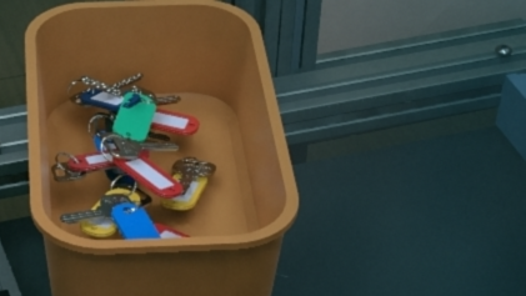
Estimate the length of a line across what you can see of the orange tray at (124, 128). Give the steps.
Real span: about 15.0 cm
Opposite edges: (28, 167), (289, 158)
Span in pixels = sqrt((289 - 28)^2 + (167 - 158)^2) = 261 px
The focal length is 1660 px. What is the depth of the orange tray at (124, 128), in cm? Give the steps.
Distance from the camera = focal length * real span / span in pixels = 1660 * 15.0 / 261 = 95.4 cm
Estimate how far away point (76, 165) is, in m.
1.01
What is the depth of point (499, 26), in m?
1.21
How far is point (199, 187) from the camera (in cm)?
103.3
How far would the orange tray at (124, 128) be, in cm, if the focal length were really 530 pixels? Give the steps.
Distance from the camera = focal length * real span / span in pixels = 530 * 15.0 / 261 = 30.5 cm
